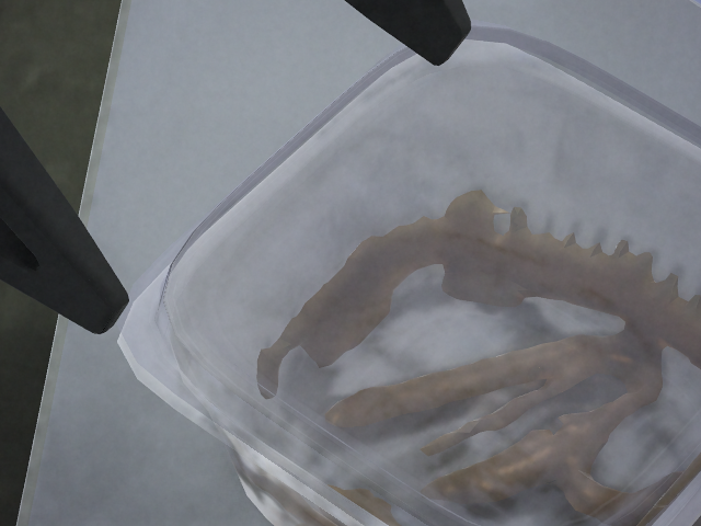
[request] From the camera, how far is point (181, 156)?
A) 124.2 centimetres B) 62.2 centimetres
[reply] B) 62.2 centimetres
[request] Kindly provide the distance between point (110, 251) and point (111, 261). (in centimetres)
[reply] 0.3 centimetres.
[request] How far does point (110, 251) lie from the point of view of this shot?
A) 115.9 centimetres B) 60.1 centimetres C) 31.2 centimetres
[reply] B) 60.1 centimetres
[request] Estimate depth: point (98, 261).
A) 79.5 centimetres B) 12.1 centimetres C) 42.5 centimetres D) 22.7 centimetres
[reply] C) 42.5 centimetres
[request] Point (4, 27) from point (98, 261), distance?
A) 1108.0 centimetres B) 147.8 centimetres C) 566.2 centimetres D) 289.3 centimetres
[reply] B) 147.8 centimetres
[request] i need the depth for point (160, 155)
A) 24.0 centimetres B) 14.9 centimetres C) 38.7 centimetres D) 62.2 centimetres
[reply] D) 62.2 centimetres
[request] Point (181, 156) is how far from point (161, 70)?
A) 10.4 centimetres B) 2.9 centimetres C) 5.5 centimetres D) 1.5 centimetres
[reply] B) 2.9 centimetres
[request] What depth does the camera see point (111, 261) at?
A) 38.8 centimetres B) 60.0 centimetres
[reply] B) 60.0 centimetres
